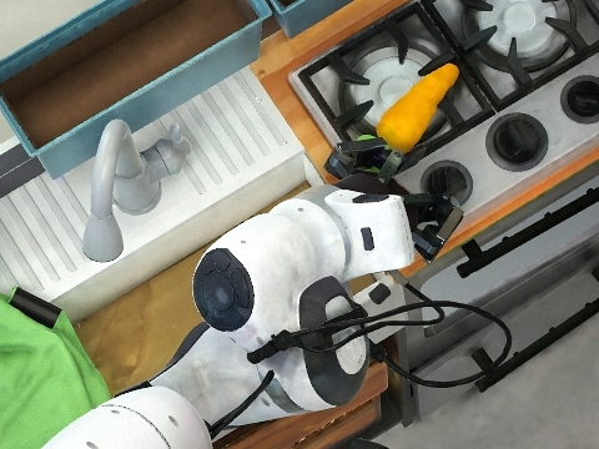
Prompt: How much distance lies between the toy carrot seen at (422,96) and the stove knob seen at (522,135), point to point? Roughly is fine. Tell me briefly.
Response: Around 0.1 metres, point to point.

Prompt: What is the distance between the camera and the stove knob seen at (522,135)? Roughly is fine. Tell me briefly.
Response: About 3.0 metres from the camera.

